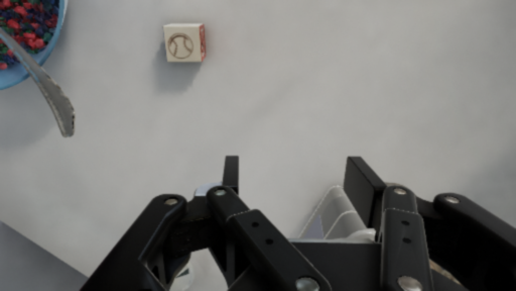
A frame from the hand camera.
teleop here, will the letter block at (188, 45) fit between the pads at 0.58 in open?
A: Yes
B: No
B
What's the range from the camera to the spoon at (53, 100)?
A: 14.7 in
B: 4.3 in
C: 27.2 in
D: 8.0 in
D
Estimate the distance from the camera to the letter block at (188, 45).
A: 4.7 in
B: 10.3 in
B
